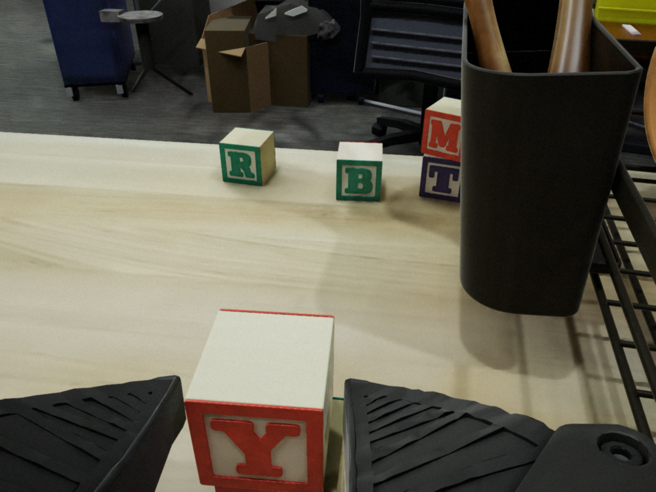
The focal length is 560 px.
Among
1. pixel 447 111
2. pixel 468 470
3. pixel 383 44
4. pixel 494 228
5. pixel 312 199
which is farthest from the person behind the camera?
pixel 383 44

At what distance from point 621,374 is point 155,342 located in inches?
7.75

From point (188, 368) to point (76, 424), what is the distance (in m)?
0.143

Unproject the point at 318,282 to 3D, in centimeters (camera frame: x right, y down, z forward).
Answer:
(-0.5, 1.9, 29.7)

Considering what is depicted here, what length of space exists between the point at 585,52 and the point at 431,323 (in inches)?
5.28

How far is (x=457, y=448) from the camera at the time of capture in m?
0.089

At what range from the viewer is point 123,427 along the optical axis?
0.354ft

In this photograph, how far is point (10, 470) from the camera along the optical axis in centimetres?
8.5

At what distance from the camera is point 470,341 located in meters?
0.260

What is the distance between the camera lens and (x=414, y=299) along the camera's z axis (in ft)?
0.936

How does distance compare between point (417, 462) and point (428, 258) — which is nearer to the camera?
point (417, 462)

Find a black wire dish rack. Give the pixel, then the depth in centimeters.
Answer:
(635, 218), 16.7 centimeters

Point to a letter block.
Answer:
(360,178)

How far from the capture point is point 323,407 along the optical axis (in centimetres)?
11.5

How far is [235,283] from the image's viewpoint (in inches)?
11.65

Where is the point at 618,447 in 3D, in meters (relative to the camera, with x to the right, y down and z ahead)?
(0.041, 0.028, 0.078)

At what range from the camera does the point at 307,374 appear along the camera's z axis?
0.123 metres

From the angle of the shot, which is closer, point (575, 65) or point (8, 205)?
point (575, 65)

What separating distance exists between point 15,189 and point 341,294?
24.9cm
